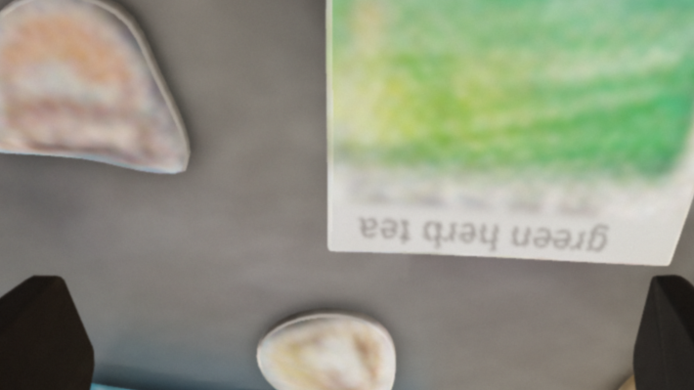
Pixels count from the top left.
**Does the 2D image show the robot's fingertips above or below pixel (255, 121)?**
below

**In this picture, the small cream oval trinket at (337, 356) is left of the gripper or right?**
left

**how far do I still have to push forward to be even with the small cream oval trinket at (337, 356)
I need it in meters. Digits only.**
0.153

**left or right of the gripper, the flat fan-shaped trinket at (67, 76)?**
left

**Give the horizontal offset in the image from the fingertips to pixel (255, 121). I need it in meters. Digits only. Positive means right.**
-0.048

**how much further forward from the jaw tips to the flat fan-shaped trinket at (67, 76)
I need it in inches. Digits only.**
6.1

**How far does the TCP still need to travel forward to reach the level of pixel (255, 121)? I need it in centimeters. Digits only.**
15.9

